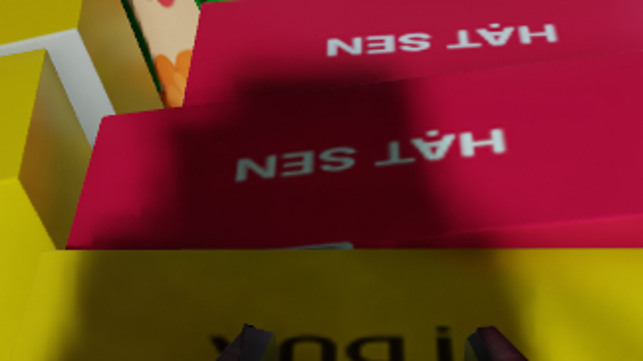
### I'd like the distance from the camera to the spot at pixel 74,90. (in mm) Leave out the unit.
246

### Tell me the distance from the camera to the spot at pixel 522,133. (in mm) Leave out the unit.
201

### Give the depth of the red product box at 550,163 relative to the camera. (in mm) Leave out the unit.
193

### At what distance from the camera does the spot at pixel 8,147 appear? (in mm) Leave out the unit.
207

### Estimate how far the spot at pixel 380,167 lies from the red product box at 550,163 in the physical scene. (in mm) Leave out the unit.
36

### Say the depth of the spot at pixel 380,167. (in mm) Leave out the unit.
202

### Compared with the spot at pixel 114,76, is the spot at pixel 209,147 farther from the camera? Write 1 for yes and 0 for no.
0

